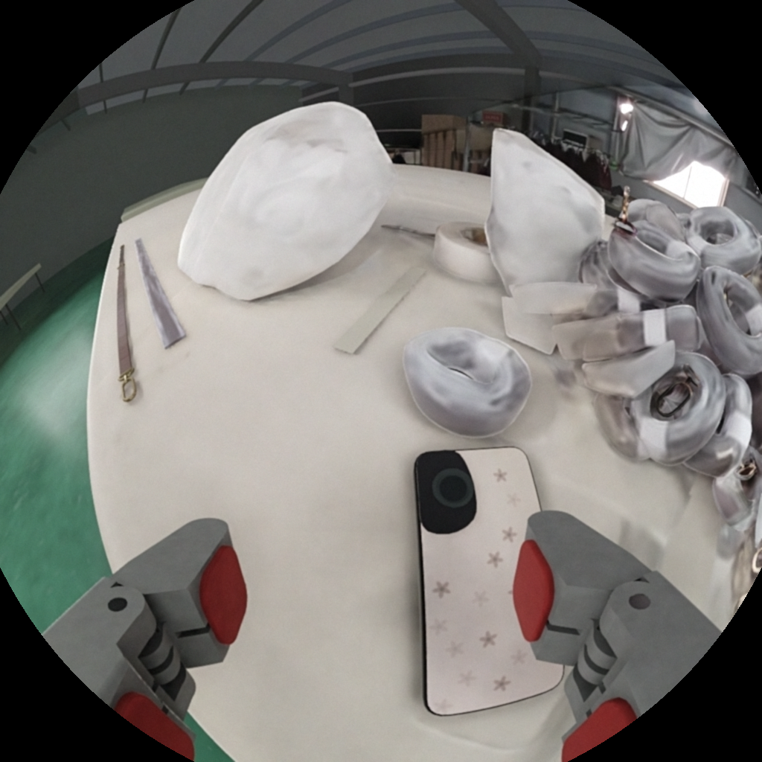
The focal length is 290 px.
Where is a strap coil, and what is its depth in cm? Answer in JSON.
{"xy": [647, 249], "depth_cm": 15.3}
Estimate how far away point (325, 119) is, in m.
0.313
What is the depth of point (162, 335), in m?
0.279
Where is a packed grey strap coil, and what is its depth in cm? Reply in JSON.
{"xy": [495, 403], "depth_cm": 17.2}
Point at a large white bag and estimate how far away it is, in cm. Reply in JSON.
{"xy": [303, 181], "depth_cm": 32.2}
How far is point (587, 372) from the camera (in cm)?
19.4
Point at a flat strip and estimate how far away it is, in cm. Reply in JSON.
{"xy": [366, 324], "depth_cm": 27.7}
